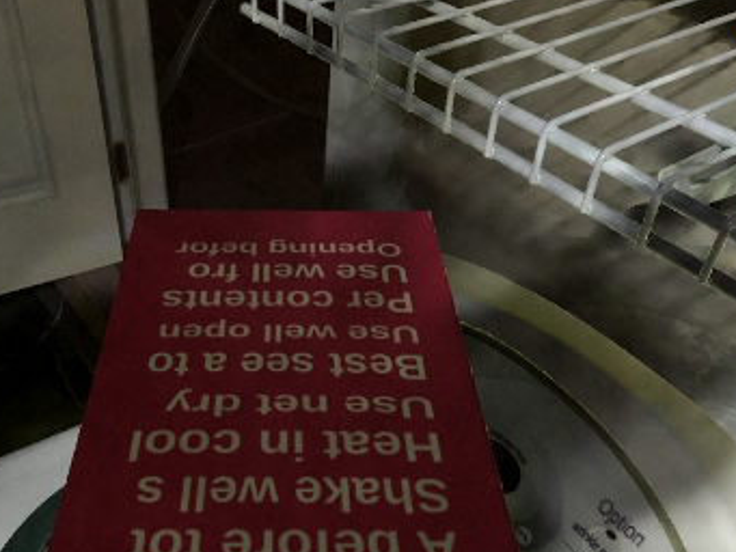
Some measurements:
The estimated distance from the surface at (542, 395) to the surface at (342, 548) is 34.4 cm.
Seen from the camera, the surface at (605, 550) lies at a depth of 40.4 cm.
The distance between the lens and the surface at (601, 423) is 41.5 cm.
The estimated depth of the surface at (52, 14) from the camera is 147.3 cm.
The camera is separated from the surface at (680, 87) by 63.5 cm.
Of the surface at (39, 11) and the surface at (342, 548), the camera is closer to the surface at (342, 548).
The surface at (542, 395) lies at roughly 43.7 cm from the camera.
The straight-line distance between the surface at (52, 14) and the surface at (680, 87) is 122.1 cm.
